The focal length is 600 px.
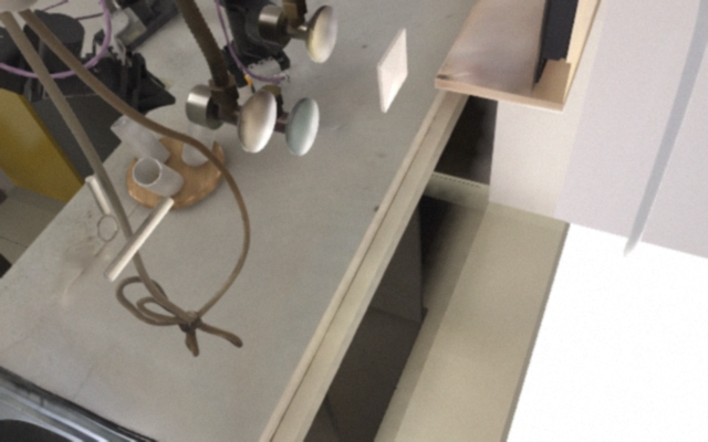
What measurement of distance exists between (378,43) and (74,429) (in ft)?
3.140

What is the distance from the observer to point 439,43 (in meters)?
1.319

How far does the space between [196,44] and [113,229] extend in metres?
0.539

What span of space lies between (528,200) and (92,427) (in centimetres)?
148.8

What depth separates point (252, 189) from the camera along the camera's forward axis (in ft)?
3.662

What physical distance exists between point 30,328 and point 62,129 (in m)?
1.140

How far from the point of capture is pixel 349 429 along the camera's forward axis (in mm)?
1513

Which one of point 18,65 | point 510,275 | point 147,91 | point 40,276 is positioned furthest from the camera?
point 510,275

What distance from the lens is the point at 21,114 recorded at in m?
1.837

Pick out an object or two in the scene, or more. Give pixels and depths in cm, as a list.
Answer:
- metal valve (254, 112): 52.4 cm
- oval valve handle (301, 116): 60.9 cm
- hanging cord (52, 41): 35.6 cm

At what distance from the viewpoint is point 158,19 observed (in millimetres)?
1447

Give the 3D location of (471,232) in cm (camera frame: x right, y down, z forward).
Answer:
(38.5, 3.8, 197.3)

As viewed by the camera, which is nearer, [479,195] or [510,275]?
[510,275]

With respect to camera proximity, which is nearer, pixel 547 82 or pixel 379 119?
pixel 547 82

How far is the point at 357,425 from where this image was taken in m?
1.516

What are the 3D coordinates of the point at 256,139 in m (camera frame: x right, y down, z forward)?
(-0.088, -0.073, 0.541)

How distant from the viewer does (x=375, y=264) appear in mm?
937

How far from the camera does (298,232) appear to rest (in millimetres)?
1044
